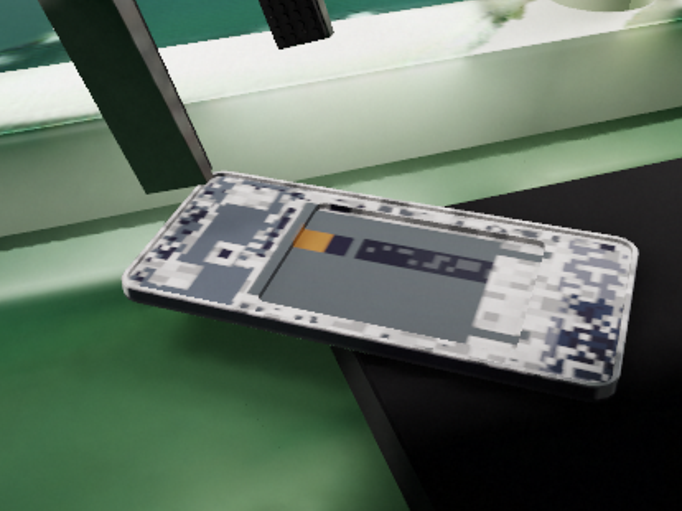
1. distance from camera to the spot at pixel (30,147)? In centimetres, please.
37.5 cm
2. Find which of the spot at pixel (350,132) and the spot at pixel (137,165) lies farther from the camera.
the spot at pixel (350,132)
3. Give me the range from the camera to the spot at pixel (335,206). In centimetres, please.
36.2 cm
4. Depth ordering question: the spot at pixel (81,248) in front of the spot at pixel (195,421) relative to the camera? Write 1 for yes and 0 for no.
0
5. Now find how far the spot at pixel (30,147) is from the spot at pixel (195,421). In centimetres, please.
14.0 cm
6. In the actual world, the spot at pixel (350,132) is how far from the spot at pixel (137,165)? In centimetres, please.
16.8 cm
